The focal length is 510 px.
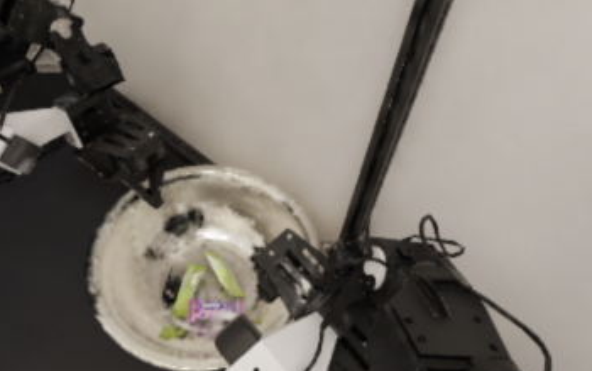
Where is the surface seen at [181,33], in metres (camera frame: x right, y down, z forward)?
(-0.139, -0.185, 0.614)

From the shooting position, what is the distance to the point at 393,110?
434mm

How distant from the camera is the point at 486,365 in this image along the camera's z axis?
0.856 feet

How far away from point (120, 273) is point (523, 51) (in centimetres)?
45.2

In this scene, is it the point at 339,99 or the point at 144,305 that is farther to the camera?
the point at 144,305

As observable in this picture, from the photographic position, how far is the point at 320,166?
58.7 centimetres

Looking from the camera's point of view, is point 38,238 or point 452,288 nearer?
point 452,288

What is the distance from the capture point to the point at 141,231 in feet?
1.991

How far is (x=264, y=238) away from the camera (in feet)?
2.092

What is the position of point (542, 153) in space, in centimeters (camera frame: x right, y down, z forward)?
(18.5, -2.5, 39.8)

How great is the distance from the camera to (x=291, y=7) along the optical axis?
475 mm

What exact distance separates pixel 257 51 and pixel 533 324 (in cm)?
38.5

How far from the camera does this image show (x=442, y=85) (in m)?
0.420

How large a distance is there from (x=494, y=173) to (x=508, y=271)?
11.0 cm

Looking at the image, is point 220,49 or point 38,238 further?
point 38,238

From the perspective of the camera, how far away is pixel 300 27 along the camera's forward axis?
483mm

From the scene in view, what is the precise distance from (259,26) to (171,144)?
273mm
